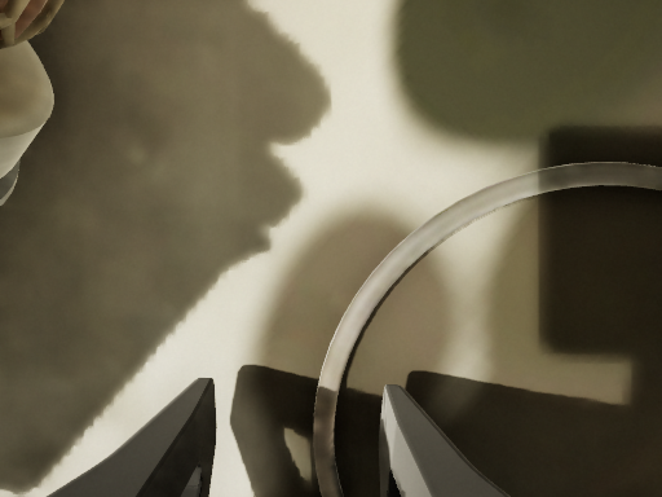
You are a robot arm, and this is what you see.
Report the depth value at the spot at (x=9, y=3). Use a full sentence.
Relative to the camera, the spot at (x=9, y=3) sits at a depth of 62 mm.

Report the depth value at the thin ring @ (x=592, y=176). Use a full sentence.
Relative to the camera, the thin ring @ (x=592, y=176) sits at a depth of 113 mm.

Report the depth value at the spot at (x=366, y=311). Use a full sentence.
Relative to the camera, the spot at (x=366, y=311) sits at a depth of 117 mm.

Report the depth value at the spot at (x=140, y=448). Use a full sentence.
Relative to the camera, the spot at (x=140, y=448) sits at a depth of 81 mm.

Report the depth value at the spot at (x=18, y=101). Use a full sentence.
Relative to the camera, the spot at (x=18, y=101) sits at a depth of 75 mm.

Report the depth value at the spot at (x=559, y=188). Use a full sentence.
Relative to the camera, the spot at (x=559, y=188) sits at a depth of 114 mm.

